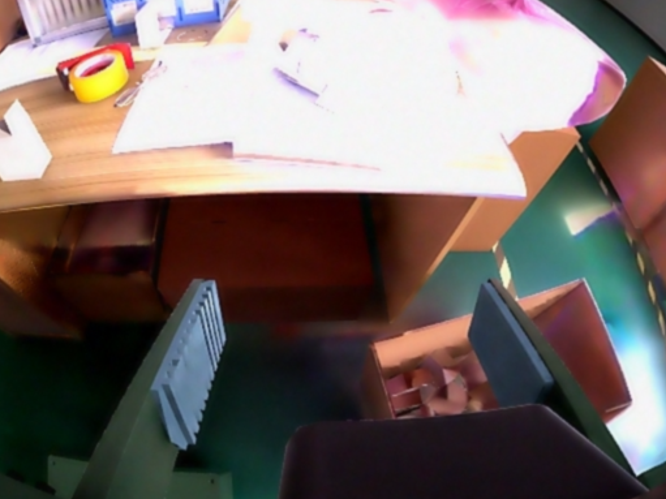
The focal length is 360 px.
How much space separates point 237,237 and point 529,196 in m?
0.982

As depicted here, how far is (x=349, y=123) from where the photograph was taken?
1.717 feet

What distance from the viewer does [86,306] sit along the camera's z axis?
103.8cm

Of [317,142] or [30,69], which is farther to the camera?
[30,69]

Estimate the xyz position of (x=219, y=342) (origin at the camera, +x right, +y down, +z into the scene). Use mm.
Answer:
(-37, 30, 111)

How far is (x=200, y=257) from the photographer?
0.975 metres

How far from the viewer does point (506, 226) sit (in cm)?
129.4

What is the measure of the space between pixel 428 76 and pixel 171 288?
81.5 cm

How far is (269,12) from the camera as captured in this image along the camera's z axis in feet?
1.576

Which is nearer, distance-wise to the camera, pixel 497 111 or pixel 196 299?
pixel 196 299

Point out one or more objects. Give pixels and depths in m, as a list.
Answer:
- small white carton [0, 143]: 0.361 m
- pink bag [527, 44]: 0.562 m
- thin framed glasses [133, 91]: 0.532 m

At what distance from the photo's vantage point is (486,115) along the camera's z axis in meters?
0.613

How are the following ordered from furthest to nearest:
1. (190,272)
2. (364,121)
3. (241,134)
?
(190,272) → (364,121) → (241,134)

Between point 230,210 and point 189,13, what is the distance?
585 millimetres

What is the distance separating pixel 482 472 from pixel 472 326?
0.351 ft

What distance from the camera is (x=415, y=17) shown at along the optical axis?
2.435 feet

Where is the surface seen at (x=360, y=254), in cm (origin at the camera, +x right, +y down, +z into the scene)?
(7.8, 1.5, 103.6)

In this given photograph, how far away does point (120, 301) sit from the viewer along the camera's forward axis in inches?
41.45
